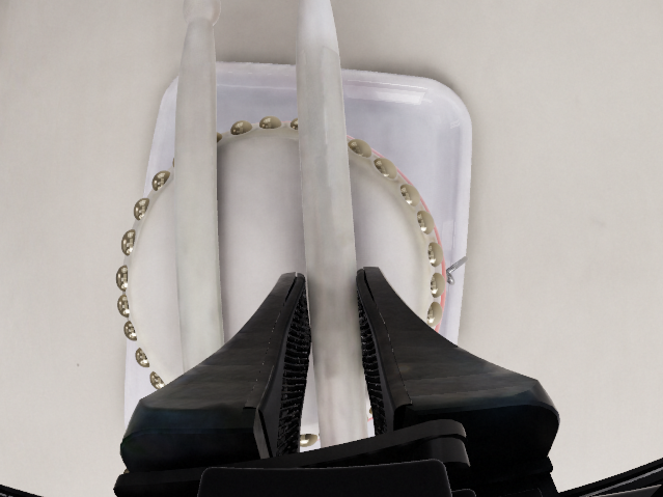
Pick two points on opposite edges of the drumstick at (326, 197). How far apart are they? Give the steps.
Actual span ≈ 1.4 cm
Endpoints: (302, 199), (350, 196)
Span in pixels = √((350 - 302)² + (199 - 196)²) = 48 px
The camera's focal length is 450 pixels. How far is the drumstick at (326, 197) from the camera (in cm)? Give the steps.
Distance = focal length × actual span / span in pixels = 450 × 1.4 / 48 = 13.1 cm
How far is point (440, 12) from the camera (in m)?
0.283
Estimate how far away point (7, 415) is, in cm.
24.4
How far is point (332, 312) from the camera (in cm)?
11.6
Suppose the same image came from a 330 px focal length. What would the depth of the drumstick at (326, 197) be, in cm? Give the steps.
Distance = focal length × actual span / span in pixels = 330 × 1.4 / 48 = 9.6 cm
